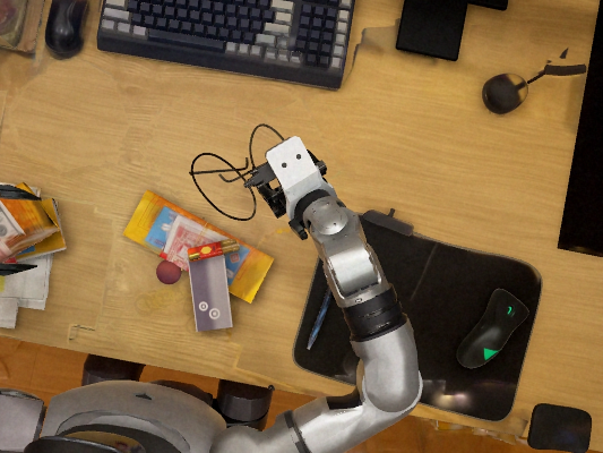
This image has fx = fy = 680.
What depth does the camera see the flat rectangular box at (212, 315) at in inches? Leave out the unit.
40.7
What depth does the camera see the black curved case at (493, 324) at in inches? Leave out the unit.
41.1
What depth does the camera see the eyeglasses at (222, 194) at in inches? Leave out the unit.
35.4
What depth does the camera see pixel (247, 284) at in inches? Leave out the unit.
41.1
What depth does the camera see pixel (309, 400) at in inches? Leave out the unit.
71.9
